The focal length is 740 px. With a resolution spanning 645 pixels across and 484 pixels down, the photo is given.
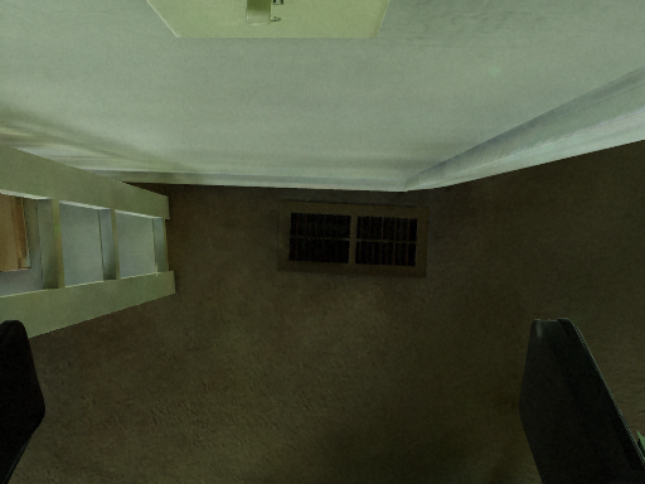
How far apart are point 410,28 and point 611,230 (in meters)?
1.24

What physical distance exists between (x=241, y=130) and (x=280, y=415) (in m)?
0.89

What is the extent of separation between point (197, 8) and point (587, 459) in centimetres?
18.9

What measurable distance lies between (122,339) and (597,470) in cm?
139.5

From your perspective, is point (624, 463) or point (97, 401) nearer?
point (624, 463)

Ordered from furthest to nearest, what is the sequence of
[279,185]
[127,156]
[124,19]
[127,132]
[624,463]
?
[279,185]
[127,156]
[127,132]
[124,19]
[624,463]

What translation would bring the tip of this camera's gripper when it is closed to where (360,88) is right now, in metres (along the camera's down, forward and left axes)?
(-0.097, 0.275, -0.029)

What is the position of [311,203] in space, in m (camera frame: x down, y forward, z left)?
(-0.073, 1.405, 0.020)

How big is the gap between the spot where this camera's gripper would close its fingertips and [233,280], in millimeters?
1285

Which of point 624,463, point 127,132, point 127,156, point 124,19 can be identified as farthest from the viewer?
point 127,156

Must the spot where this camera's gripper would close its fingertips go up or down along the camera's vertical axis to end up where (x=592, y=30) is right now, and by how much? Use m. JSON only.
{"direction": "up", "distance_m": 0.090}

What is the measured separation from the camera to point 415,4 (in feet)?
0.82

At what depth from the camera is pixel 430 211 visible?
55.37 inches

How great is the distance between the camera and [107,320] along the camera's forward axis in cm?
141.7

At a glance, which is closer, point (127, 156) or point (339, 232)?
point (127, 156)

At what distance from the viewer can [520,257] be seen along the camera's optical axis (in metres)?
1.41

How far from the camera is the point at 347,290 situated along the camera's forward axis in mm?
1412

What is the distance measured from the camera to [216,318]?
141.5 cm

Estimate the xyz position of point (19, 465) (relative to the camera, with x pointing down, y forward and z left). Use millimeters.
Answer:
(431, 1426, 584)

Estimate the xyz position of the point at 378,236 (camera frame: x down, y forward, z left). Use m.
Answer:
(-0.011, 1.403, -0.106)

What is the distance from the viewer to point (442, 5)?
24.9 centimetres

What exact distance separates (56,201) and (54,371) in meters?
0.70

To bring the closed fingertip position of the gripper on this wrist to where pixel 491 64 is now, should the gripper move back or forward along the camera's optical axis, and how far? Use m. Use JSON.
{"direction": "forward", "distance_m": 0.200}

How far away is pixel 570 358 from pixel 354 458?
136.6 centimetres

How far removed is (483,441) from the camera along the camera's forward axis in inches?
55.79

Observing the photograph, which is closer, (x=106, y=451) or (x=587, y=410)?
(x=587, y=410)

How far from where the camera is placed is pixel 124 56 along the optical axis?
0.35 metres
